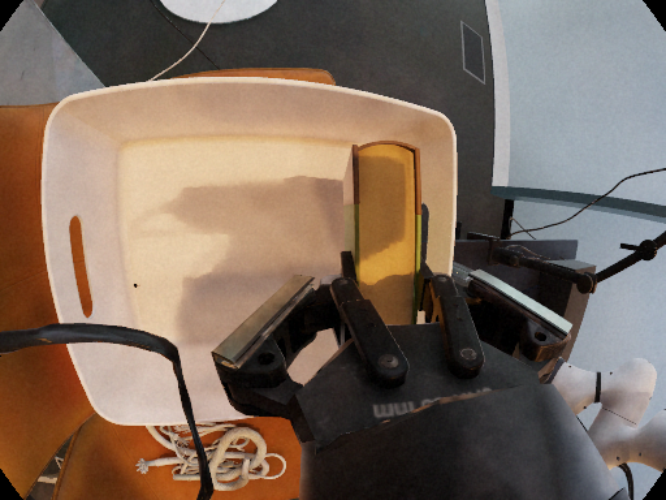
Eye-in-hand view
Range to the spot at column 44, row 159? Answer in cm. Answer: 11.6 centimetres
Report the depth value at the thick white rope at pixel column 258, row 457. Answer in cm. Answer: 41.2 centimetres
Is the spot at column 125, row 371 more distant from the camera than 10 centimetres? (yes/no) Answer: Yes
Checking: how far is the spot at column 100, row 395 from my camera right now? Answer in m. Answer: 0.171 metres
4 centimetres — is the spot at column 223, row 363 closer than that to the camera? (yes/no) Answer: No
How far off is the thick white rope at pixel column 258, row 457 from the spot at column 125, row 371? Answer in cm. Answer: 33.4 centimetres
